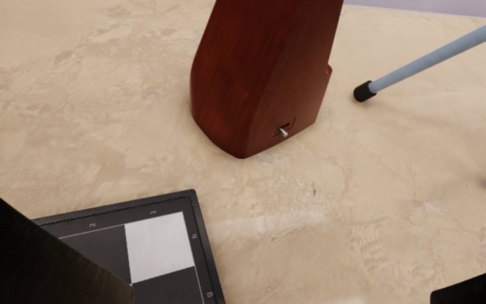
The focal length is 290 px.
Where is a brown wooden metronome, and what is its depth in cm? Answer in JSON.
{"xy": [247, 85], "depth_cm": 20.8}
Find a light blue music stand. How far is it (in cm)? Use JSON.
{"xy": [442, 55], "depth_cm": 25.9}
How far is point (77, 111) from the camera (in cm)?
24.9
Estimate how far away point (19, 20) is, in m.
0.301
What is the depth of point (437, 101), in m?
0.375
